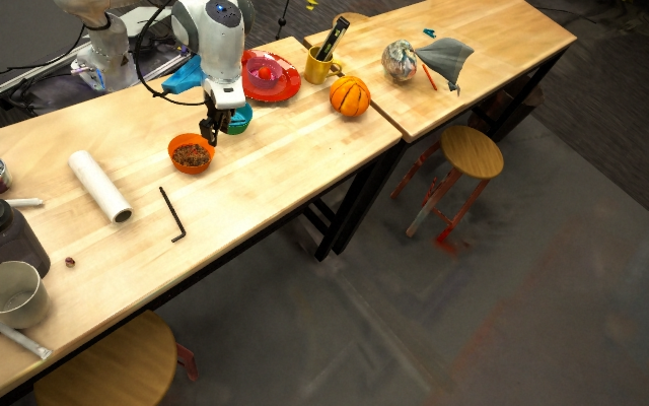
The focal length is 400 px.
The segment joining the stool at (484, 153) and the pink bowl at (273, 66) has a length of 1.15 m.
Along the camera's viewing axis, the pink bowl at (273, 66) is 1.38 m out.
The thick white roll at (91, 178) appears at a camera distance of 0.95 m.
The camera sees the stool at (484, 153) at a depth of 1.98 m.
